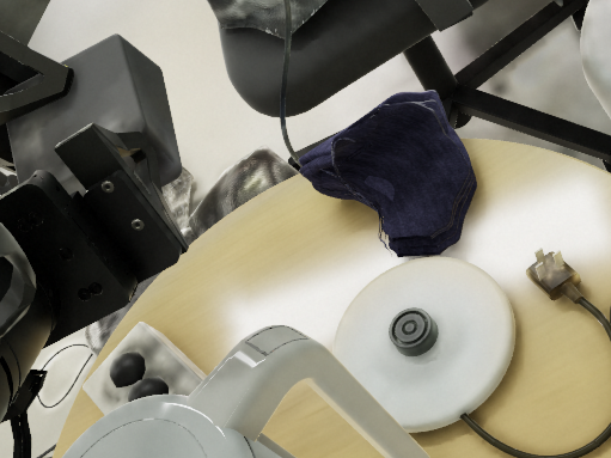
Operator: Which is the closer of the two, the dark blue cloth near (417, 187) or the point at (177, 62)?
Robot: dark blue cloth near (417, 187)
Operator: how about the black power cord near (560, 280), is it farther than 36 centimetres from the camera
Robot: yes
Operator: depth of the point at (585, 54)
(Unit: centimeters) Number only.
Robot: 144.0
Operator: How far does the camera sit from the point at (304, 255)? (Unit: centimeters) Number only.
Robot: 80.2
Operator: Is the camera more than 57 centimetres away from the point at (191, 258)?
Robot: yes
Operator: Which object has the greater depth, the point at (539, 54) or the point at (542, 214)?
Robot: point at (539, 54)
